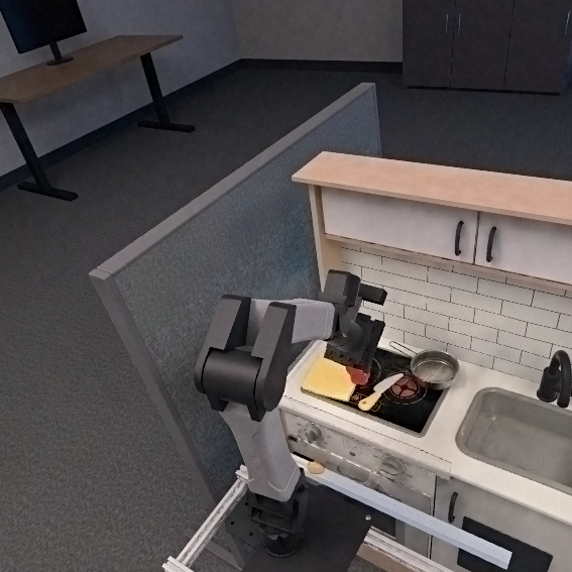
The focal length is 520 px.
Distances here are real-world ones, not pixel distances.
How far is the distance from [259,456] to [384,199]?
499 mm

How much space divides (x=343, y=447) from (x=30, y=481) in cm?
135.2

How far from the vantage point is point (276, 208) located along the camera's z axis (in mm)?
1256

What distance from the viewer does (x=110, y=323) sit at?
2550mm

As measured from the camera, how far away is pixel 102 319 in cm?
258.7

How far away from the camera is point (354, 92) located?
149.5 cm

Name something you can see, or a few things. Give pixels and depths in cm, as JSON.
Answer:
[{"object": "silver pot", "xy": [426, 371], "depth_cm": 109.1}]

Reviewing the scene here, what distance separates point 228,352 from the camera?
59.6cm

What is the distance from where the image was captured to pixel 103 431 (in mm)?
1991

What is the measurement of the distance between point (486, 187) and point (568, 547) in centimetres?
61.9

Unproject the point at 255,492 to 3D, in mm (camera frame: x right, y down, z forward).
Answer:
(-44, 298, 732)

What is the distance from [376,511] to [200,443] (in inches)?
16.92

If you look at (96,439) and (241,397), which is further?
(96,439)

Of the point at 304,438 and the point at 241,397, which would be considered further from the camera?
the point at 304,438

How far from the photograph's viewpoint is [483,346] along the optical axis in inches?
41.65

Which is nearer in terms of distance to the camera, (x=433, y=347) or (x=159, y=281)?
(x=159, y=281)

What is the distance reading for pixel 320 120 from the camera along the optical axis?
135.3cm

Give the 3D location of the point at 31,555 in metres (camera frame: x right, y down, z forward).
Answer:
(-0.808, 0.856, 1.611)
